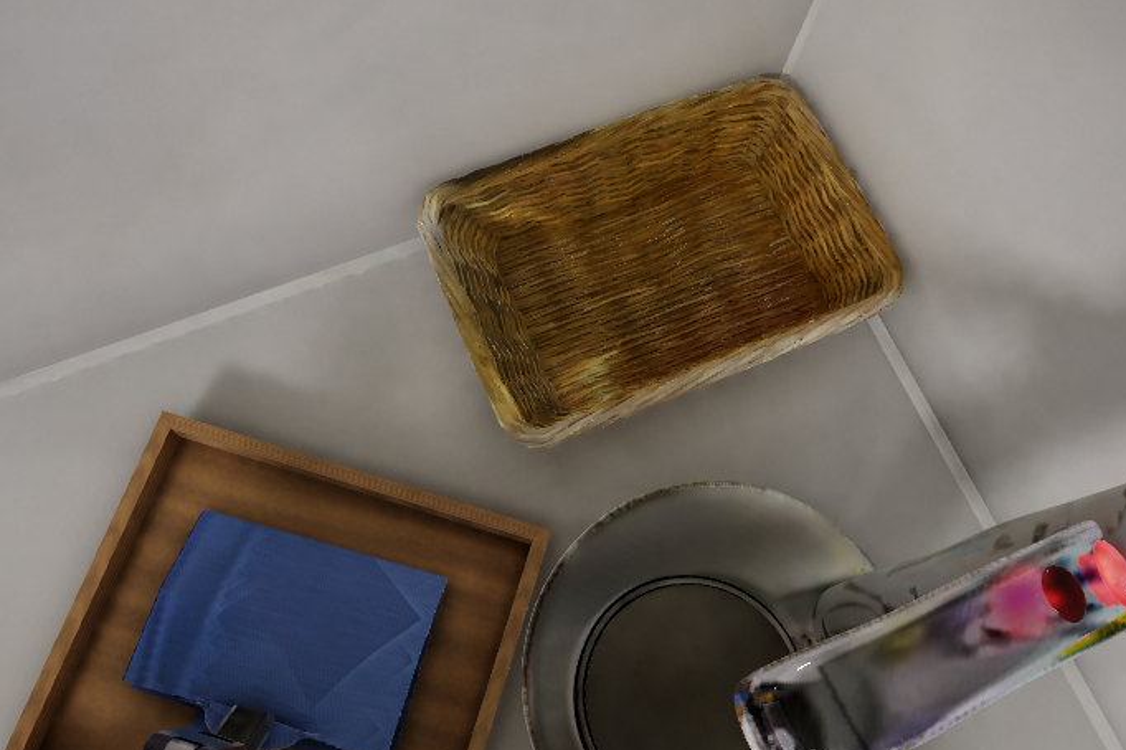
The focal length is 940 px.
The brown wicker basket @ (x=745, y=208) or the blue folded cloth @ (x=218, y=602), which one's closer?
The blue folded cloth is nearer.
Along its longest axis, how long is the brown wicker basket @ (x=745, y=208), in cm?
24.8 cm, roughly.
